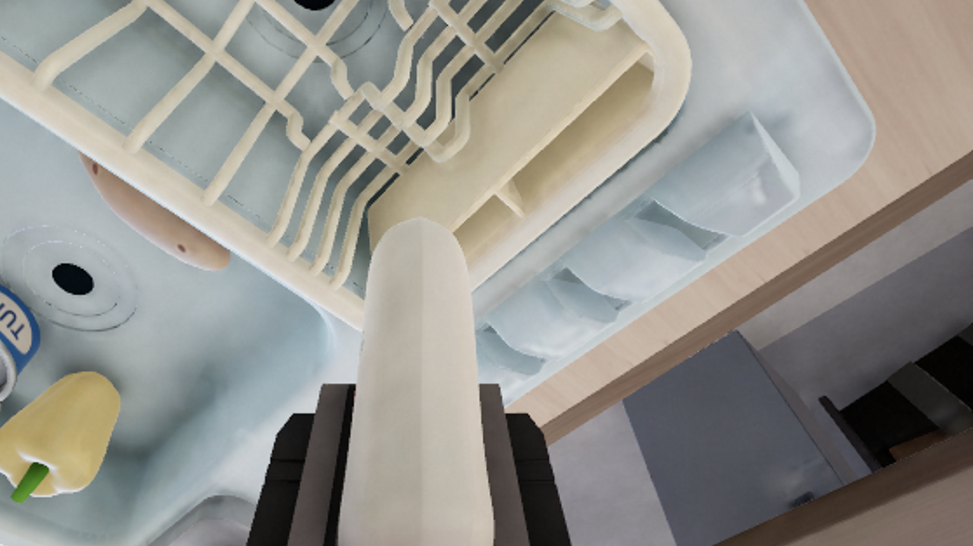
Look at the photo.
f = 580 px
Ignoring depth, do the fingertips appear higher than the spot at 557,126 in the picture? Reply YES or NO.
NO.
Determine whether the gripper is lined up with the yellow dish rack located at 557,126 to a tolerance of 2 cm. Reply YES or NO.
NO
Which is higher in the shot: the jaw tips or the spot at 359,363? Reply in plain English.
The spot at 359,363 is higher in the shot.
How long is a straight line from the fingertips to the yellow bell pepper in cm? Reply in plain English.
Around 21.7 cm to the yellow bell pepper.
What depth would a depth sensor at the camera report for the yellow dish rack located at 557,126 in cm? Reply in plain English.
It's 15.6 cm away.
